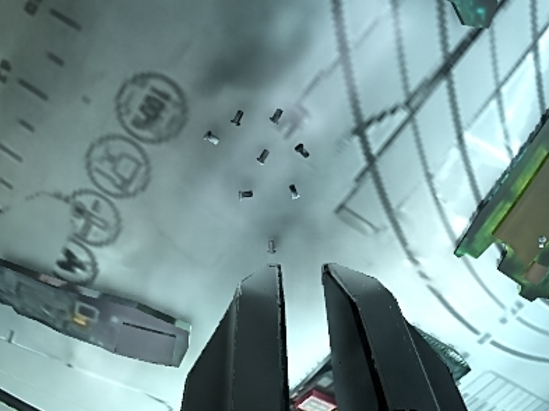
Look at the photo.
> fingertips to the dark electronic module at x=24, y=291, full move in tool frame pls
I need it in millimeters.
Left: 86 mm, down: 14 mm, forward: 8 mm.
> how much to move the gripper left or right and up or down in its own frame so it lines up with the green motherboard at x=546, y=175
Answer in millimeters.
Right: 71 mm, up: 23 mm.
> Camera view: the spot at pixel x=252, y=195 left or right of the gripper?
Left.
